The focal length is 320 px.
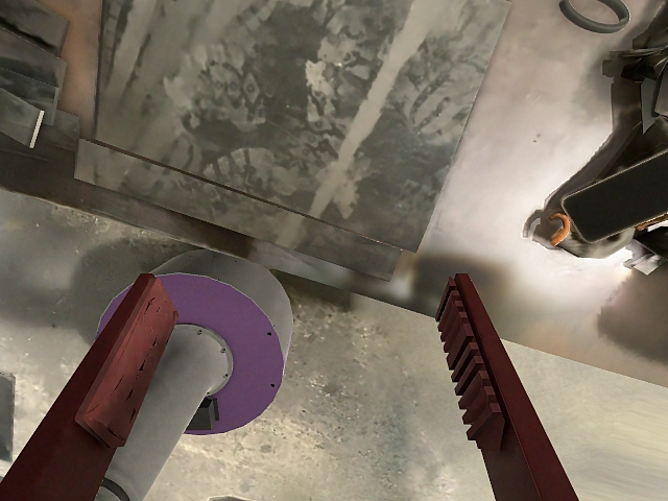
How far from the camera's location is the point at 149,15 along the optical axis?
40.6cm

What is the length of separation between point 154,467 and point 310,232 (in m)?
0.567

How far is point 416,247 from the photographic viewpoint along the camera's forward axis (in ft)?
1.619

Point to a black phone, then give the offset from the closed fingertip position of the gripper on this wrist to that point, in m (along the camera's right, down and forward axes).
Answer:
(640,185), offset (0.417, -0.103, 0.319)

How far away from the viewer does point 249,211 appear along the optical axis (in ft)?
1.561

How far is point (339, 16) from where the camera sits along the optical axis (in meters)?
0.409

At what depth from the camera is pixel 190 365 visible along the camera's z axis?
83.9 cm

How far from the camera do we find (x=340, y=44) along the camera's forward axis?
41.7cm

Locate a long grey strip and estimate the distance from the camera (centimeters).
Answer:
(366, 222), 48.2 centimeters

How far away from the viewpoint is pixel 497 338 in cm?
8.7

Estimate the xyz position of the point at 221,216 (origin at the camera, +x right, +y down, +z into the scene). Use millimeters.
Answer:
(-166, -50, 477)

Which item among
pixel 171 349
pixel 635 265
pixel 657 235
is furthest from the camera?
pixel 171 349

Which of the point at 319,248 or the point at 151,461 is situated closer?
the point at 319,248

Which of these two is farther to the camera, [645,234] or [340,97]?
[645,234]

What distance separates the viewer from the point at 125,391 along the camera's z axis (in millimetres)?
87

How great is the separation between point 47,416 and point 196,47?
0.470 m

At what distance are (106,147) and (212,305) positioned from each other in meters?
0.557

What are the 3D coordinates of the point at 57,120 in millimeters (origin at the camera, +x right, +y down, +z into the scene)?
(-375, -176, 439)

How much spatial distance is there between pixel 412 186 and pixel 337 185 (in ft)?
0.357
